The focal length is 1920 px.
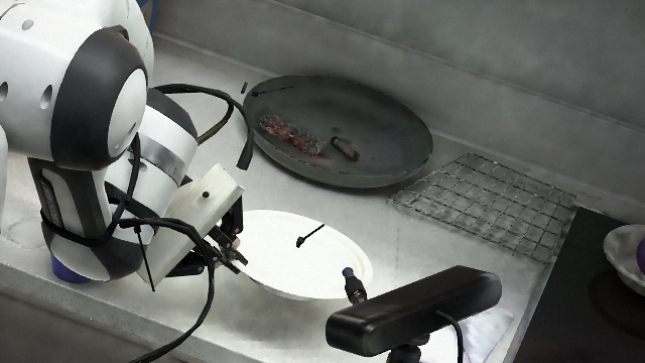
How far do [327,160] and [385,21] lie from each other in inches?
9.09

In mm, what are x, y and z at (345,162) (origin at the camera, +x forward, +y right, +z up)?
(2473, 29, 24)

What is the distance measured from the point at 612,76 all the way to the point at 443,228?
1.052 ft

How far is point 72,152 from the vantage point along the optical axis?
54.83 inches

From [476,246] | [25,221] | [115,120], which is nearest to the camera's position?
[115,120]

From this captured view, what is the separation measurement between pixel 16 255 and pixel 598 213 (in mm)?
794

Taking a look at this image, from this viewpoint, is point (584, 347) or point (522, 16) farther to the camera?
point (522, 16)

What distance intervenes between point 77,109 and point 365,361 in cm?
81.6

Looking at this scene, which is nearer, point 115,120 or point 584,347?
point 115,120

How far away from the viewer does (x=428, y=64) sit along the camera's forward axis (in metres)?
2.570

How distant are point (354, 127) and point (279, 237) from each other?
1.390ft

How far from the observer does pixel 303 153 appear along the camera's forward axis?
2468mm

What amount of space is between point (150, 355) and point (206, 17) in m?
1.013

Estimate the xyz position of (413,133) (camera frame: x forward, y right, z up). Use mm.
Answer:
(2557, 121, 64)

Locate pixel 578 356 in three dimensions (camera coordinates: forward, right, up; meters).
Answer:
(2.214, 0.295, -0.201)

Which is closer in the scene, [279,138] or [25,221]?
[25,221]

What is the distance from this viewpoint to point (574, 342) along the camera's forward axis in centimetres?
223.7

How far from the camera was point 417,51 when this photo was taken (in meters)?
2.577

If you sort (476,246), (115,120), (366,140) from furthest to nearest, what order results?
1. (366,140)
2. (476,246)
3. (115,120)

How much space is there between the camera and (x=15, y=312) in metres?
2.326

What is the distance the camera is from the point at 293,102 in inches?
101.49

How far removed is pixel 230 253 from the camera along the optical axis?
2051mm

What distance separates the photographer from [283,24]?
260.9cm
